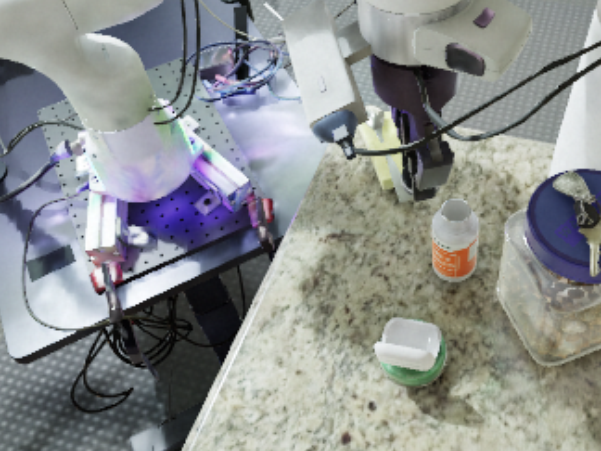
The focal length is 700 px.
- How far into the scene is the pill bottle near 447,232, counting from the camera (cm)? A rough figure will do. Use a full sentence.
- From where the picture was taken, the pill bottle near 447,232 is about 71 cm away.
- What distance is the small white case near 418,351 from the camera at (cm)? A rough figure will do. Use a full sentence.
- In camera coordinates, the small white case near 418,351 has a depth of 66 cm.
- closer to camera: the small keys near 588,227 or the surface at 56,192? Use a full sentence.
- Depth-wise, of the small keys near 588,227 and the surface at 56,192, the nearer is the small keys near 588,227.
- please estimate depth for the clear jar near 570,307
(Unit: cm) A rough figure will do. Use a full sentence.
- In camera coordinates, the clear jar near 570,307 has a depth of 59 cm.
